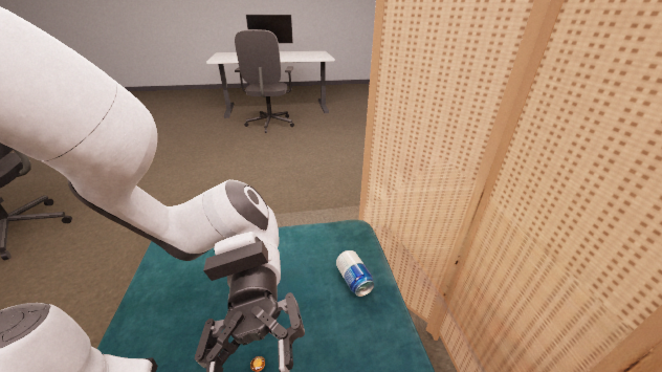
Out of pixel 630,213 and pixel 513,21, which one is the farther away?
Pixel 513,21
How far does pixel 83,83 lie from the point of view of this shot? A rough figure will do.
26 cm
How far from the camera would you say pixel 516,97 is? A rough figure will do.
77 cm
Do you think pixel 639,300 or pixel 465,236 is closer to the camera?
Pixel 639,300
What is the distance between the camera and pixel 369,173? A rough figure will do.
127 cm
